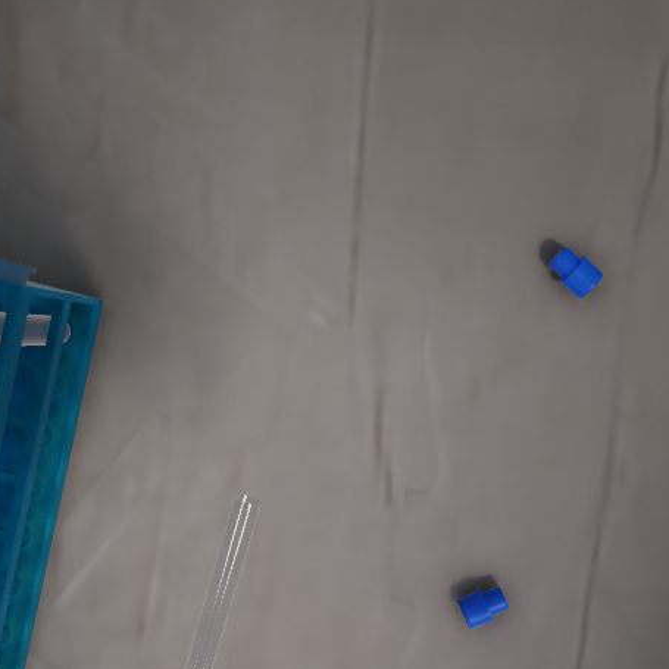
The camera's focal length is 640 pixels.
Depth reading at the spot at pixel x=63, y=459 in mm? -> 272
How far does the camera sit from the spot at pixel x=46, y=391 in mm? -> 245
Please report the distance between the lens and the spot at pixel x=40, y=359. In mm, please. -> 245
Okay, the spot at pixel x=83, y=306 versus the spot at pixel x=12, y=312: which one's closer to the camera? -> spot at pixel x=12, y=312
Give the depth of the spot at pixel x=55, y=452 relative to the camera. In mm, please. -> 275
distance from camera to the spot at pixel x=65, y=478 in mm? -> 277
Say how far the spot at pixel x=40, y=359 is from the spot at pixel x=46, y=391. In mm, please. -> 12
